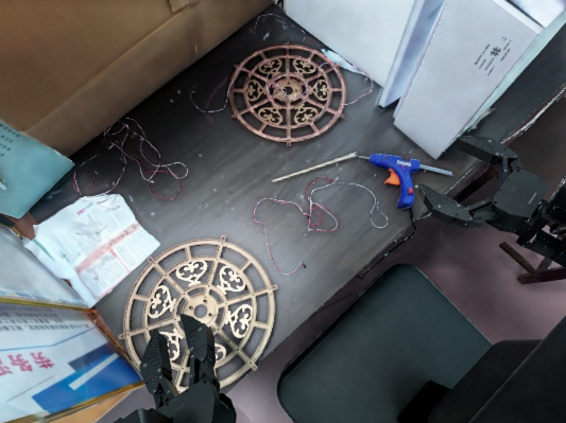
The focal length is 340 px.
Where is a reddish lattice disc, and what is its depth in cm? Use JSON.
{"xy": [294, 84], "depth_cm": 76.8}
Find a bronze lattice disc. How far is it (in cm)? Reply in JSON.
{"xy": [215, 307], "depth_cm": 60.5}
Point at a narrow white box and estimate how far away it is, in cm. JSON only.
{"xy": [458, 72], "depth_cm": 53.8}
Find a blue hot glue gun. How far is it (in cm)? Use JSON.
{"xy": [401, 170], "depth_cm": 69.4}
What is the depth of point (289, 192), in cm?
69.1
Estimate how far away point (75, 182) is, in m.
0.668
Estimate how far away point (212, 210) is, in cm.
67.1
